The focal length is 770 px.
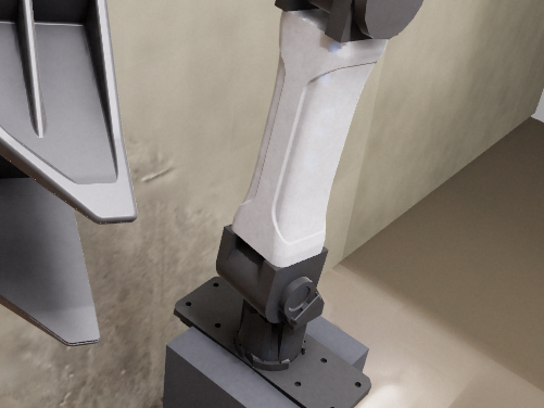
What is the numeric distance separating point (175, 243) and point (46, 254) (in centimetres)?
116.4

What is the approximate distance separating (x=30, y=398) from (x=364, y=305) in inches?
37.53

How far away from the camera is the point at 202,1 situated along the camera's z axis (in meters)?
1.203

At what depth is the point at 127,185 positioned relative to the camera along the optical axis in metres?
0.226

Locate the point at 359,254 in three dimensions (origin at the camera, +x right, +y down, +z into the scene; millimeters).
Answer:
(248, 142, 2182)

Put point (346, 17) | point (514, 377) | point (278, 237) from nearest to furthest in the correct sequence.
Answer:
1. point (346, 17)
2. point (278, 237)
3. point (514, 377)

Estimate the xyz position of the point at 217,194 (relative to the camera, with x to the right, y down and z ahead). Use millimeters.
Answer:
(-105, -18, 1491)

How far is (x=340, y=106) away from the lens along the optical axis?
56.6cm

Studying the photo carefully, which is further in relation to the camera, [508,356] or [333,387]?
[508,356]

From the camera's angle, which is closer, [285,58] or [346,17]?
[346,17]

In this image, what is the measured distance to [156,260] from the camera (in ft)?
4.706

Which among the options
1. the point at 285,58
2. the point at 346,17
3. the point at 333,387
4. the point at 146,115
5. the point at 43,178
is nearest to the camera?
the point at 43,178

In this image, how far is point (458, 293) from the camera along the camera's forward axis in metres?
2.103

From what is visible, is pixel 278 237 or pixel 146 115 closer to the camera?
pixel 278 237

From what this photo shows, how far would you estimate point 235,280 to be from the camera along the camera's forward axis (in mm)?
654

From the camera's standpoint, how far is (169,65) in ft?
3.980

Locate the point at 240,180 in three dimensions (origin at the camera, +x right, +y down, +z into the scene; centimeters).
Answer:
(-6.2, -4.6, 153.1)

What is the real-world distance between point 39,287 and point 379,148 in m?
1.737

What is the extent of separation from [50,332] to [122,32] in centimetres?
88.4

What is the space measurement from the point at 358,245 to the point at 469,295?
329 millimetres

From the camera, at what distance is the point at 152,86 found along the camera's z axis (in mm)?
1204

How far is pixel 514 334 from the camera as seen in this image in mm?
2003

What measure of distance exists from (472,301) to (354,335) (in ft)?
1.236
